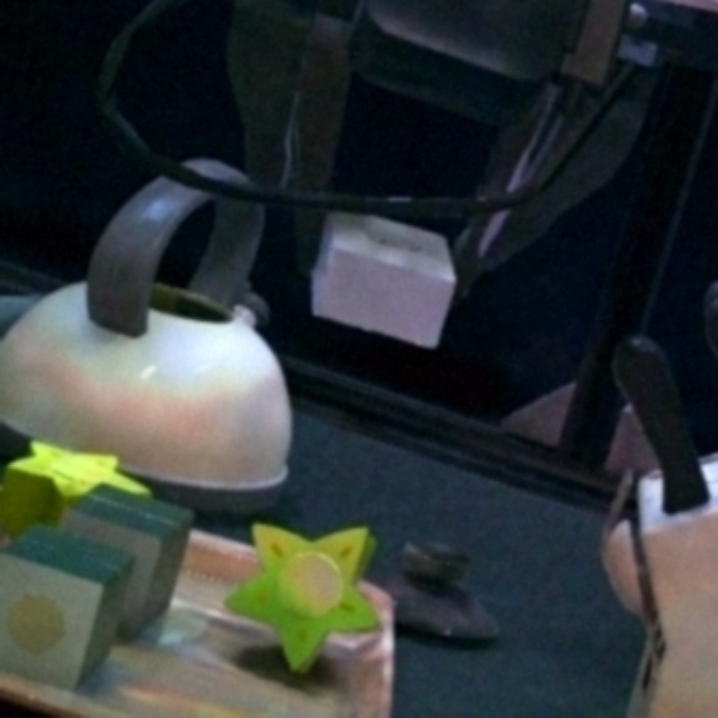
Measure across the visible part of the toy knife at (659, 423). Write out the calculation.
Real span ~ 5.7 cm
Edges: (630, 336), (688, 511)
Span in the image = sqrt((688 - 630)**2 + (511 - 336)**2) = 184 px
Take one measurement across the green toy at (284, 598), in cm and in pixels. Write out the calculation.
Real span ~ 4.6 cm
Edges: (230, 596), (366, 602)
Span in the image = sqrt((366 - 230)**2 + (602 - 596)**2) = 136 px
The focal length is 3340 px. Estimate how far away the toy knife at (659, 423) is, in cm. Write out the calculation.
Distance from the camera = focal length * real span / span in the image = 3340 * 5.7 / 184 = 103.5 cm
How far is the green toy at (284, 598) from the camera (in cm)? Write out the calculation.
Distance from the camera = focal length * real span / span in the image = 3340 * 4.6 / 136 = 113.0 cm
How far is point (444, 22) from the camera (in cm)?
76.0
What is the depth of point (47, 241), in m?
1.537
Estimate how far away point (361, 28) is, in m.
0.764
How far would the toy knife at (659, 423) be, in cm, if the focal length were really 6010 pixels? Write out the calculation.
Distance from the camera = focal length * real span / span in the image = 6010 * 5.7 / 184 = 186.2 cm
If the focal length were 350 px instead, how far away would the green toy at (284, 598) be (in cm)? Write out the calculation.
Distance from the camera = focal length * real span / span in the image = 350 * 4.6 / 136 = 11.8 cm
